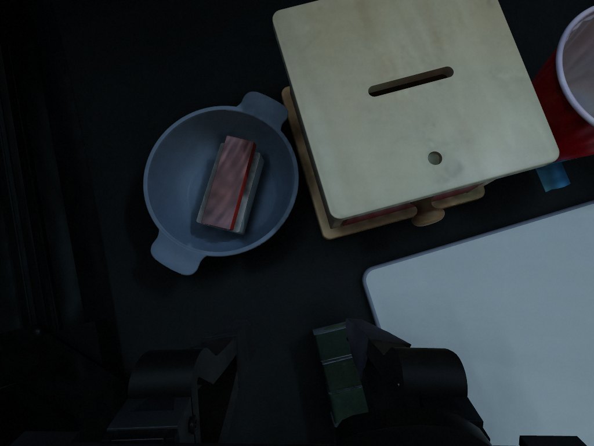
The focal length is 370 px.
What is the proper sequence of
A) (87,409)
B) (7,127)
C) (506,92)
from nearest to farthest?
(506,92) < (87,409) < (7,127)

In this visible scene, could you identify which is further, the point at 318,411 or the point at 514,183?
the point at 514,183

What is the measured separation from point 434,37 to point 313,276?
0.203 meters

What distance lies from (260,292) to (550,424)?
25.8 cm

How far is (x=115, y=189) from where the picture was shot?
340 millimetres

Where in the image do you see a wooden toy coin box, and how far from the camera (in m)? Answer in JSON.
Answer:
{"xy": [357, 74], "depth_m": 0.243}

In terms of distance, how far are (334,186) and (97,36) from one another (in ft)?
1.005

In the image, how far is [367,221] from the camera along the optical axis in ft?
1.067

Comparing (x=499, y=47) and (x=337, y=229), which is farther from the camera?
(x=337, y=229)

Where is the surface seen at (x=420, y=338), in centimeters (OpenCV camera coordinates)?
(10.3, 9.7, 31.0)

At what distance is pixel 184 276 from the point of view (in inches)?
12.89

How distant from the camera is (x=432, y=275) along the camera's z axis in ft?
1.048

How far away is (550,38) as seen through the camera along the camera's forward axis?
1.197 feet

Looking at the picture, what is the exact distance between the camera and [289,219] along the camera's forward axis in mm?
335

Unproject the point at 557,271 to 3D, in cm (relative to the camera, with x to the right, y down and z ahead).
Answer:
(22.3, 4.2, 31.9)

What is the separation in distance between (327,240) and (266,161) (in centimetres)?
9.1

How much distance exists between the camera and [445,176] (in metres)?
0.231

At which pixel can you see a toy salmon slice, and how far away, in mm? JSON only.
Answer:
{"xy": [233, 191], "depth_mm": 300}

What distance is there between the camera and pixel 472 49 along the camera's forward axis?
9.68 inches
